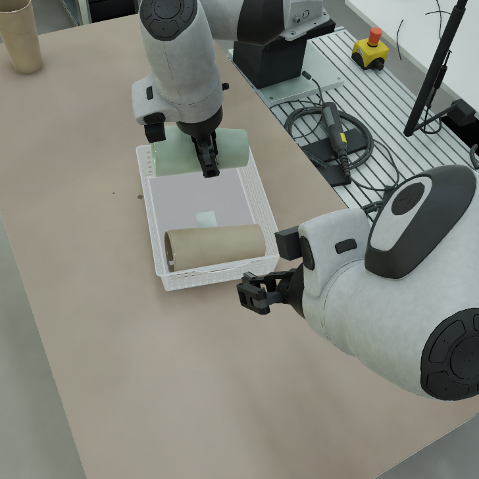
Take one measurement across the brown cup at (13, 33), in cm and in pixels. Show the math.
Physical size ≈ 7.7 cm
Edge pixels: (2, 38), (35, 24)
Apparent size = √((35 - 2)² + (38 - 24)²) = 36 px
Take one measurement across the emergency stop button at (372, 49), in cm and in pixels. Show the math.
Physical size ≈ 10.0 cm
Edge pixels: (354, 43), (387, 54)
Apparent size = √((387 - 354)² + (54 - 43)²) = 35 px
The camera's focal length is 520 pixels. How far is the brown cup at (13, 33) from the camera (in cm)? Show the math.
Depth = focal length × physical size / apparent size = 520 × 7.7 / 36 = 111.2 cm
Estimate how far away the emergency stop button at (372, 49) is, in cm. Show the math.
Depth = focal length × physical size / apparent size = 520 × 10.0 / 35 = 148.6 cm
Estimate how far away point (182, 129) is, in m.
0.786
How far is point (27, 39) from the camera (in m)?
1.128
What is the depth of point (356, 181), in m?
1.212
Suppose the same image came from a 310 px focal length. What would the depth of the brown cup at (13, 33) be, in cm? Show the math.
Depth = focal length × physical size / apparent size = 310 × 7.7 / 36 = 66.3 cm
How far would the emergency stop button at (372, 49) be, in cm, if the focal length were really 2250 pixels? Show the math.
Depth = focal length × physical size / apparent size = 2250 × 10.0 / 35 = 642.9 cm
